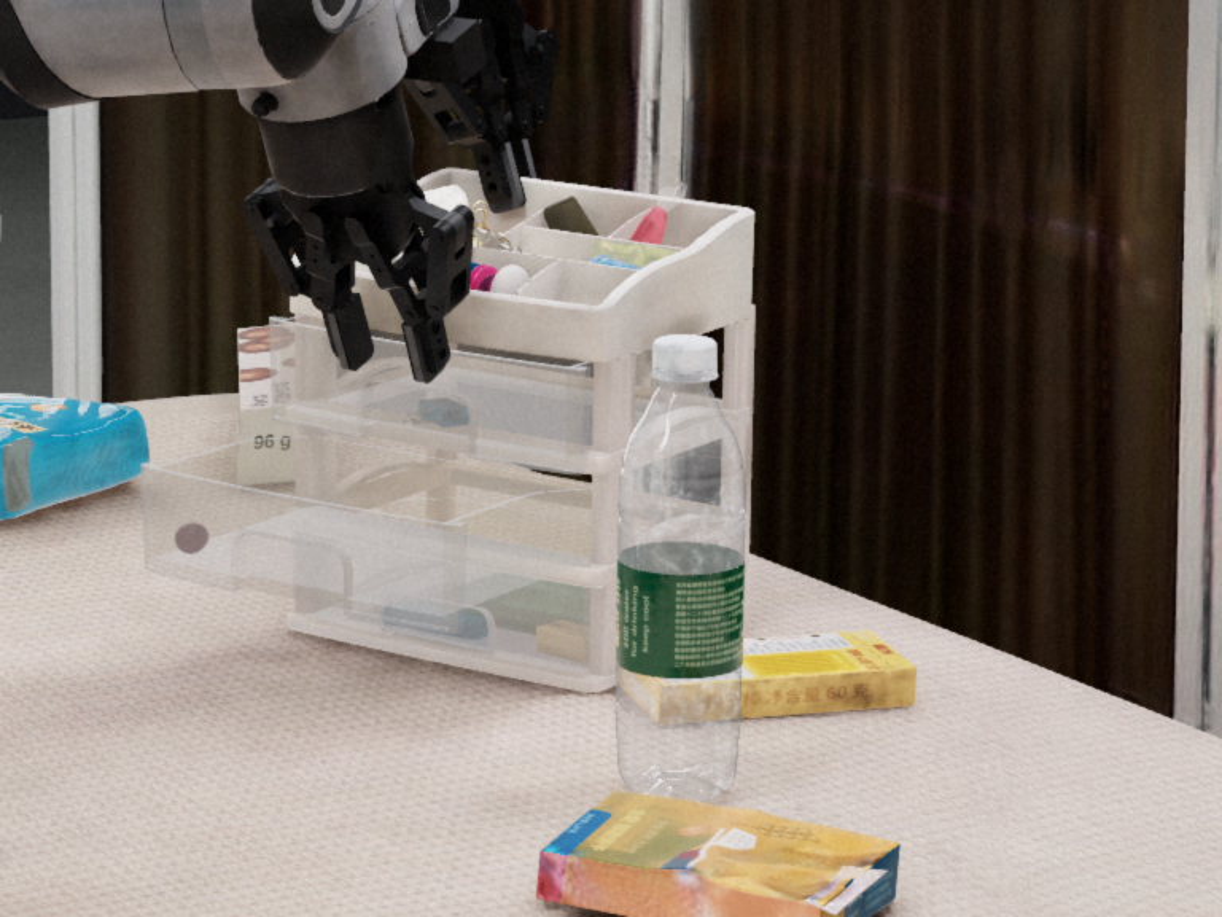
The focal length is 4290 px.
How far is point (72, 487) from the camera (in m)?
2.655
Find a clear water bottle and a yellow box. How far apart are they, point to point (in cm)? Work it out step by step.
Clear water bottle: at (683, 591), depth ~ 207.8 cm
Yellow box: at (770, 663), depth ~ 227.5 cm
Offset in the image plane ~ 6.6 cm
Depth offset = 227.5 - 207.8 = 19.7 cm
Distance = sqrt(offset in the image plane**2 + depth offset**2) = sqrt(6.6**2 + 19.7**2) = 20.8 cm
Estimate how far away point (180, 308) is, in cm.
319.4
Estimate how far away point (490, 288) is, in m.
2.309
